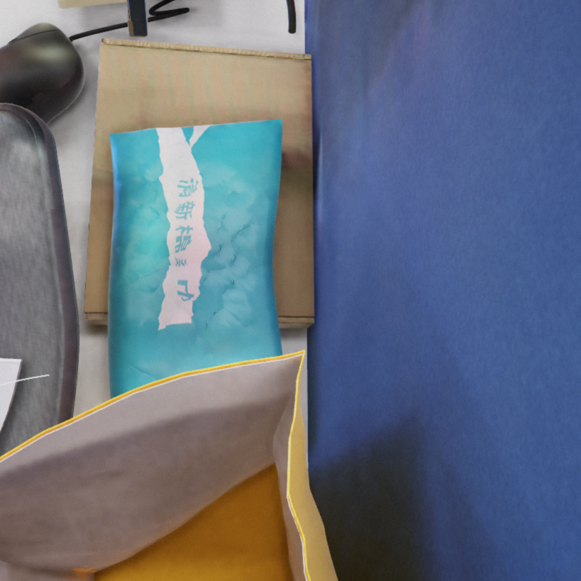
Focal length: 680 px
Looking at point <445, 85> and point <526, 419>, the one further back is point <445, 85>.
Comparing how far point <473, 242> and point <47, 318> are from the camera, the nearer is point <473, 242>.
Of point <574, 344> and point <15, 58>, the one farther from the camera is point <15, 58>.
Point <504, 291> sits 0.210 m from the camera.
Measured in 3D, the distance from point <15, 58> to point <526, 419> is 0.449 m.
